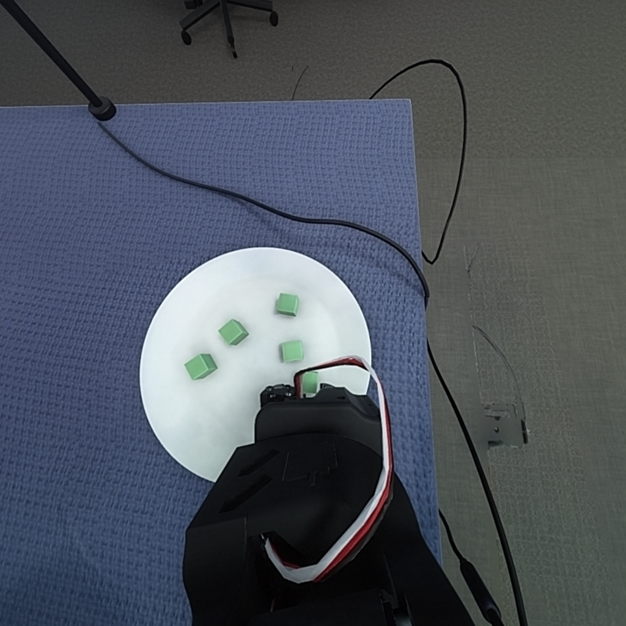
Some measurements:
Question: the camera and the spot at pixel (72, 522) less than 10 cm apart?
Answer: No

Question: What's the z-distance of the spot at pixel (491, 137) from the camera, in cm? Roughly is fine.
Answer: Approx. 115 cm

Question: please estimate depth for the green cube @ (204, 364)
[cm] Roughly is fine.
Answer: Approx. 22 cm

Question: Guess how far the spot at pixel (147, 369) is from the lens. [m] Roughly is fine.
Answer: Approx. 0.23 m

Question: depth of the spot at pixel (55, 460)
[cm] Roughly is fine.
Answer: Approx. 23 cm

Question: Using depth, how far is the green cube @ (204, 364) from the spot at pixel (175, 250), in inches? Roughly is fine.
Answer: Approx. 6 in

